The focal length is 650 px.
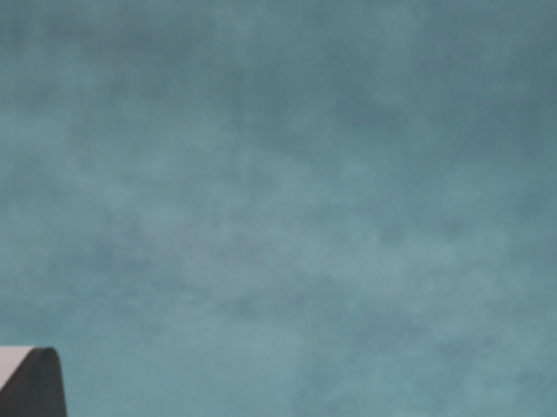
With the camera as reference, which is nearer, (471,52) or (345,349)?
(471,52)

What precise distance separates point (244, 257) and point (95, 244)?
3.8 cm

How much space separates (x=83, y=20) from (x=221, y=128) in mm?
39

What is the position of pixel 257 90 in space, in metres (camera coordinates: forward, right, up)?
(0.152, -0.005, 0.028)

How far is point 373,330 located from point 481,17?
0.274ft

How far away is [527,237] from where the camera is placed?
161 millimetres

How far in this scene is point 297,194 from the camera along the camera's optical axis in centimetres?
16.0

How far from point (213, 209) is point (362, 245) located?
3.9 centimetres

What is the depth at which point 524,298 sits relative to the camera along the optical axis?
0.167 m

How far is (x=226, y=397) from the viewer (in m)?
0.181

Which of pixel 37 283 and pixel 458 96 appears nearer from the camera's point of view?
pixel 458 96

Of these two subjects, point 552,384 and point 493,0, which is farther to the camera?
point 552,384

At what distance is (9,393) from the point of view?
0.236ft

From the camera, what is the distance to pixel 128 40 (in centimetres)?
14.9

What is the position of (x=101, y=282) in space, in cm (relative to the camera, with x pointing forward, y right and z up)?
(17.0, -4.5, -1.9)

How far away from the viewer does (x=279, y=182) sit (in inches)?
6.26

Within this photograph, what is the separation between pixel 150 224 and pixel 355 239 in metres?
0.052

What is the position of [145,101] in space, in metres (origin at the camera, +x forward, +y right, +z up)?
(0.154, -0.031, 0.025)

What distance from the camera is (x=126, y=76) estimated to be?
152 millimetres

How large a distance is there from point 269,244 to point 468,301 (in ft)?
0.177

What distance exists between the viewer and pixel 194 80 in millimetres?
151
